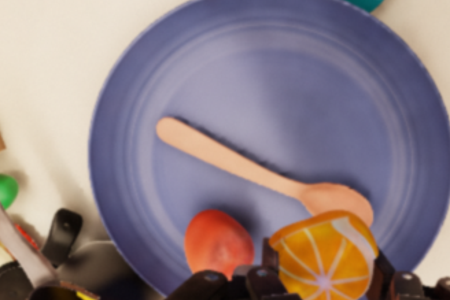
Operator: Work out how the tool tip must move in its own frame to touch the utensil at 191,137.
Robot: That's 3.2 inches to the left, 2.1 inches up and 2.6 inches forward.
